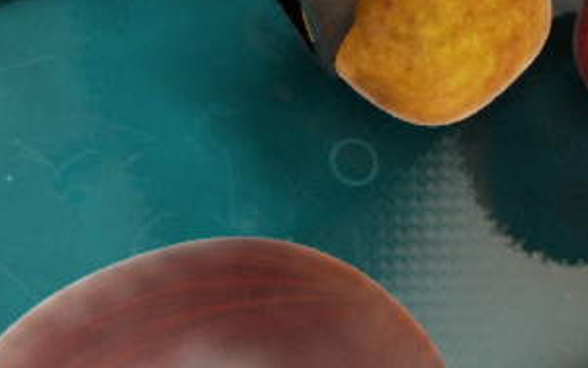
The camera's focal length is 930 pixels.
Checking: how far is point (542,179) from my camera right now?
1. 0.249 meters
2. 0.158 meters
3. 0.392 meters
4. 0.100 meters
1
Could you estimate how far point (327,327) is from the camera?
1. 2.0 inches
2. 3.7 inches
2
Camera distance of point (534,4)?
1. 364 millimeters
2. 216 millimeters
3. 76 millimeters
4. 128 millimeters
2
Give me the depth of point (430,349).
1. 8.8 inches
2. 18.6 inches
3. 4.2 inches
3
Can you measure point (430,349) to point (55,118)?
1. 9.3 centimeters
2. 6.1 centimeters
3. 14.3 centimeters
3
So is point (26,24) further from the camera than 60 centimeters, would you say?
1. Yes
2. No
2
